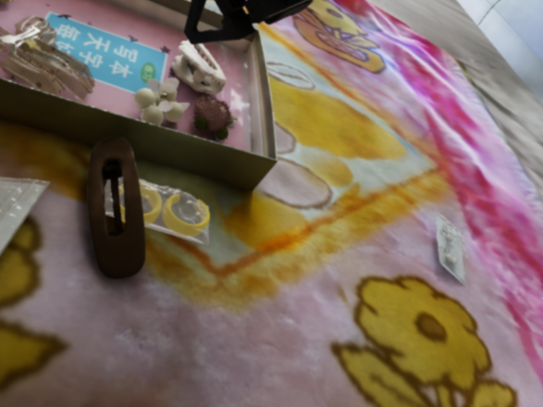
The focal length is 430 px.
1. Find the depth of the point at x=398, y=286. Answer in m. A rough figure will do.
0.41
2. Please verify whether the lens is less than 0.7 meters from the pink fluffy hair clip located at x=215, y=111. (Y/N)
Y.
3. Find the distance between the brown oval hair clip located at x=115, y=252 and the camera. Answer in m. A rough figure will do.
0.26
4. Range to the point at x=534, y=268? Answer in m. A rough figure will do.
0.57
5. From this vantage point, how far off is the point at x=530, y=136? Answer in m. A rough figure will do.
0.92
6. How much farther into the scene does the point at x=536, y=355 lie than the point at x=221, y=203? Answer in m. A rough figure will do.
0.10
